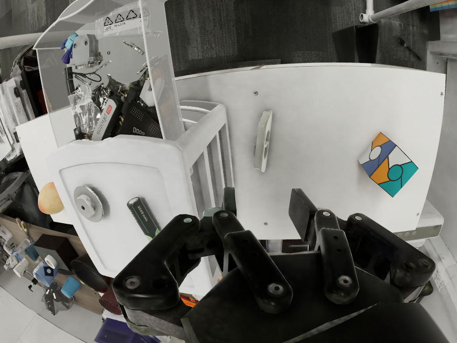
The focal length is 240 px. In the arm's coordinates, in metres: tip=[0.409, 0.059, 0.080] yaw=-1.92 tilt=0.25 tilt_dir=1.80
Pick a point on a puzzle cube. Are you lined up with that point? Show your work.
Puzzle cube: at (394, 173)
Spot straight below the gripper: (268, 130)
Gap right in the picture: about 0.181 m
Gap up in the picture: about -0.021 m
Picture right, in the arm's axes = (cos(yaw), sin(yaw)) = (cos(-1.92), sin(-1.92)) = (-0.342, -0.940)
Picture up, in the arm's axes = (-sin(yaw), cos(yaw)) = (0.940, -0.342)
Move = gap right * picture right + gap up * picture up = 0.181 * (-0.342, -0.940) + (-0.021) * (0.940, -0.342) = (-0.082, -0.163) m
Goal = tip + move = (0.409, 0.059) + (-0.082, -0.163) = (0.327, -0.104) m
Distance to move = sqrt((-0.082)^2 + (-0.163)^2) = 0.182 m
Lined up (within 0.02 m)? 0.182 >= 0.02, so no
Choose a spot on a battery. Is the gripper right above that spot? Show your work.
Battery: at (135, 203)
Spot straight below the gripper: (268, 130)
Gap right in the picture: about -0.107 m
Gap up in the picture: about -0.025 m
Picture right, in the arm's axes = (cos(yaw), sin(yaw)) = (cos(-1.92), sin(-1.92)) = (-0.342, -0.940)
Picture up, in the arm's axes = (-sin(yaw), cos(yaw)) = (0.940, -0.342)
Move = gap right * picture right + gap up * picture up = -0.107 * (-0.342, -0.940) + (-0.025) * (0.940, -0.342) = (0.013, 0.109) m
Goal = tip + move = (0.409, 0.059) + (0.013, 0.109) = (0.422, 0.168) m
Distance to move = sqrt(0.013^2 + 0.109^2) = 0.110 m
Lined up (within 0.02 m)? 0.110 >= 0.02, so no
